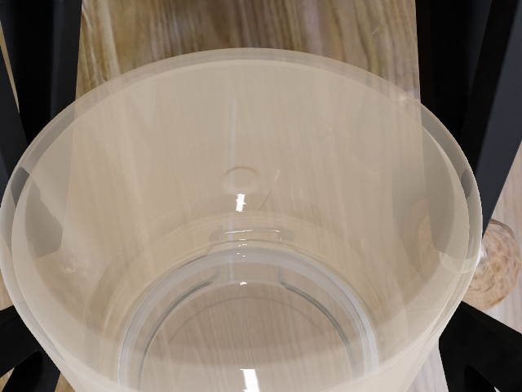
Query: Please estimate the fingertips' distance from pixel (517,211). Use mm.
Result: 317 millimetres.
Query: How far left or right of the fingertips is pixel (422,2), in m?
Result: Right: 0.039 metres.
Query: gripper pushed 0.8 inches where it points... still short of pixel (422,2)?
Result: Yep.
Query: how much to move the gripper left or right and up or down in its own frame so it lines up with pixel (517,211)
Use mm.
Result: Right: 189 millimetres and down: 96 millimetres.
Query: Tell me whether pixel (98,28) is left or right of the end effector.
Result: Left.
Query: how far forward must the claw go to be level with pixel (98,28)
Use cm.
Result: 34.4 centimetres.
